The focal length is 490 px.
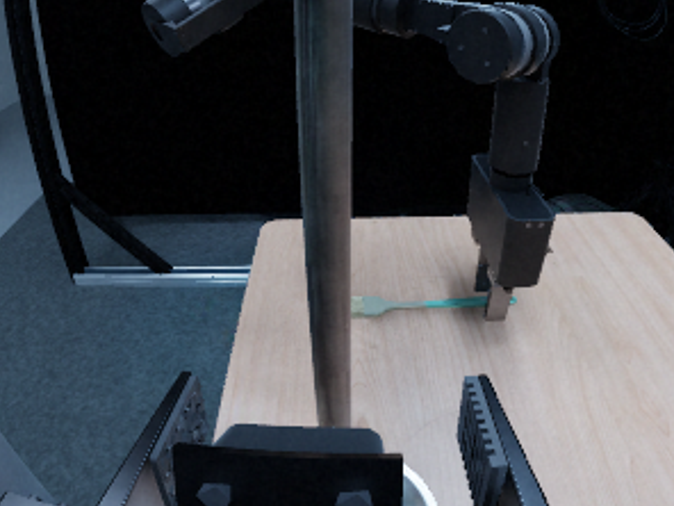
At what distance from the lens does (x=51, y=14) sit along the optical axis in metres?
1.431

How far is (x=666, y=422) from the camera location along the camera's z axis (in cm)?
37.6

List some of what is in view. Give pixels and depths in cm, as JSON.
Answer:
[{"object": "teal handled basting brush", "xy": [383, 306], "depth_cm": 53.4}]

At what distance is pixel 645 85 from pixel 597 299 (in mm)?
1245

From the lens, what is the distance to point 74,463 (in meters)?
1.004

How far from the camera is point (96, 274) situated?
1.573 meters

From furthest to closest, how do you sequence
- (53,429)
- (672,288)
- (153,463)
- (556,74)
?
(556,74)
(53,429)
(672,288)
(153,463)

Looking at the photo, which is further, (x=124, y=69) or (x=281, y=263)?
(x=124, y=69)

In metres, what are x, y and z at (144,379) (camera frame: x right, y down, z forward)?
(-0.519, 0.346, 1.244)

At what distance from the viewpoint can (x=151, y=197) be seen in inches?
72.35

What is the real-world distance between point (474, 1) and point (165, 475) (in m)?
1.575

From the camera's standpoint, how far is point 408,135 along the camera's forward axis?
164.6cm

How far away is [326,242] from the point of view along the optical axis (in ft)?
0.594

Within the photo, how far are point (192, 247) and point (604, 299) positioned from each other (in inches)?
59.66

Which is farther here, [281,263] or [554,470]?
[281,263]

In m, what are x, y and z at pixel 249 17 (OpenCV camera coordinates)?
(-0.287, -0.744, 1.434)

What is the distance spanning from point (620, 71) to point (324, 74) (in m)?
1.746

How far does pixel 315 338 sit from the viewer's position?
21.2 cm
